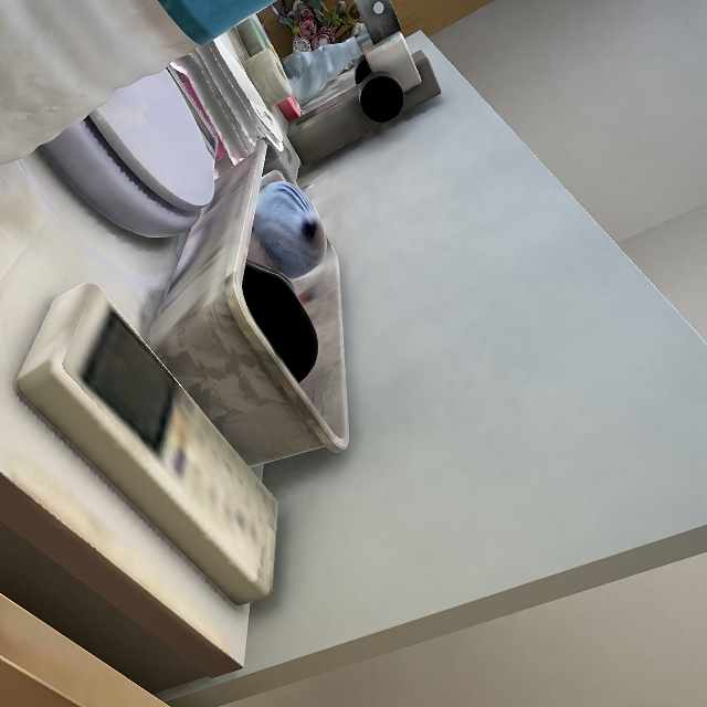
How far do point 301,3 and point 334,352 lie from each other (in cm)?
86.7

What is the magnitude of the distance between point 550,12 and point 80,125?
4.667ft

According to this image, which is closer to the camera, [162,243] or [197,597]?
[197,597]

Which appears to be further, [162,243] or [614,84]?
[614,84]

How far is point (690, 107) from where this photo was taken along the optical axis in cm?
154.4

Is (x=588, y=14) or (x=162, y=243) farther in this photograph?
(x=588, y=14)

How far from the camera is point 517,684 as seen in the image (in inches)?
39.76

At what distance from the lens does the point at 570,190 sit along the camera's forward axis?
165.5cm

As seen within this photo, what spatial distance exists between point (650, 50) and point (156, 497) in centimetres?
163.9

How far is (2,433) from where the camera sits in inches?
8.30

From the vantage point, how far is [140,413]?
25.3 cm

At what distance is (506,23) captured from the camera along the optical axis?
1416 millimetres

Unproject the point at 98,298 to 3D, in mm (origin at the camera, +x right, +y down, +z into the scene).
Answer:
(-107, -23, 259)

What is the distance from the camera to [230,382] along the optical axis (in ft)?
1.041

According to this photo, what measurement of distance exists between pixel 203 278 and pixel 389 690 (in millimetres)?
1014

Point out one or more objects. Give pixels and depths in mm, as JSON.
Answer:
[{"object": "grey microscope stand", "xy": [390, 83], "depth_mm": 688}, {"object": "white remote control", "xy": [117, 434], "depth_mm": 235}]

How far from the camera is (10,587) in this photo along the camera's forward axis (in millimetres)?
241

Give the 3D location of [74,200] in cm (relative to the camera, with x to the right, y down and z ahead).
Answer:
(-14.1, -7.7, 31.1)
